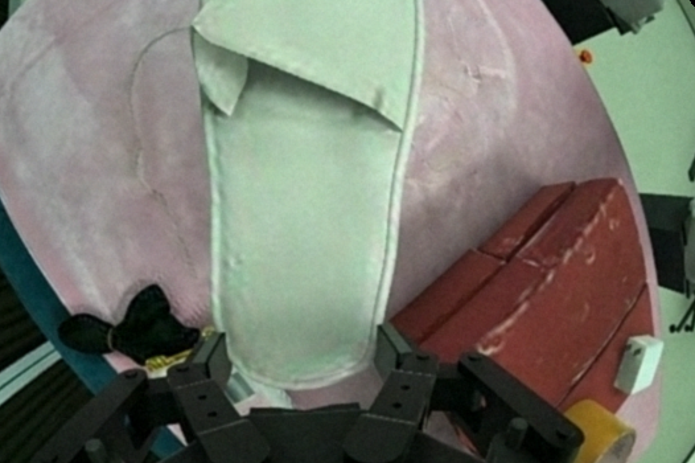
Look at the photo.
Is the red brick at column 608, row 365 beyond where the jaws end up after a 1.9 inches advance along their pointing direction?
No.

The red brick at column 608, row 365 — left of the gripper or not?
No.

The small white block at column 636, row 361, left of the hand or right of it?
right

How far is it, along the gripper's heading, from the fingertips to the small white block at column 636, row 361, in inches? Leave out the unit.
0.4

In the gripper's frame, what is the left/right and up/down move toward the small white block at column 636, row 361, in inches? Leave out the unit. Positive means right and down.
[12.1, 2.0]

